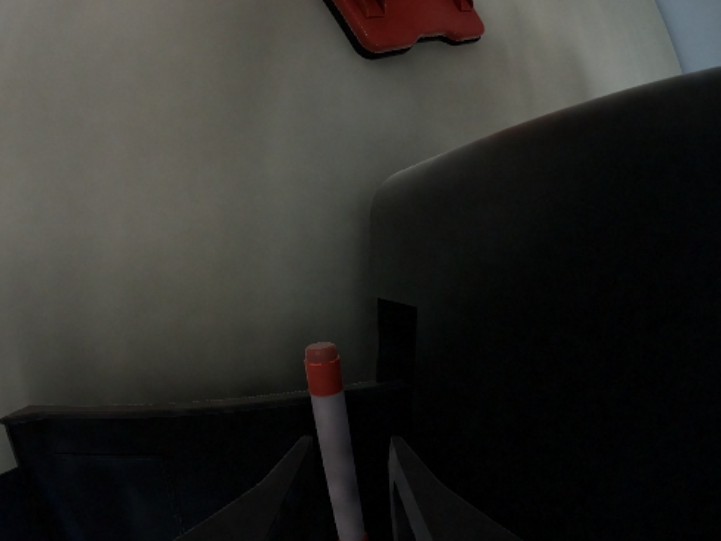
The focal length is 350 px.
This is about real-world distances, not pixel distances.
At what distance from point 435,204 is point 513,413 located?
6.2 cm

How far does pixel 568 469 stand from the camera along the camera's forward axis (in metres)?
0.053

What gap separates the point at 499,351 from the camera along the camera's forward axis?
0.247 ft

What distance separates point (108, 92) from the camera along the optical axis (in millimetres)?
116

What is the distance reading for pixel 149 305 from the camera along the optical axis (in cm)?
13.0

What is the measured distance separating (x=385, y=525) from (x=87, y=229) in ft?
0.680

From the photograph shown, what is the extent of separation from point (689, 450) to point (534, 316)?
0.042 meters

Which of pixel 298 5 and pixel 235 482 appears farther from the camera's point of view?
pixel 298 5

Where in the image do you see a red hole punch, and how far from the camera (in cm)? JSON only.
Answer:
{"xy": [385, 16], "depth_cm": 15.6}

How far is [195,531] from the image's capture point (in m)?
0.044

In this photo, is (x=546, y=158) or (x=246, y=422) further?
(x=246, y=422)

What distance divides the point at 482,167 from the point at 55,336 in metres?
0.180

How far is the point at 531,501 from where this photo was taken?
5.9 centimetres

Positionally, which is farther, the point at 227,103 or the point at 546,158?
the point at 227,103

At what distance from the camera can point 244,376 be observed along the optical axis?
14.8 cm

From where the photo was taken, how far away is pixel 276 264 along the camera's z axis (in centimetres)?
15.3

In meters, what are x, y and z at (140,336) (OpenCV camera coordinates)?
(-0.097, 0.028, 0.129)

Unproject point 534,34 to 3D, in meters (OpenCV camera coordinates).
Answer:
(0.153, -0.210, 0.230)
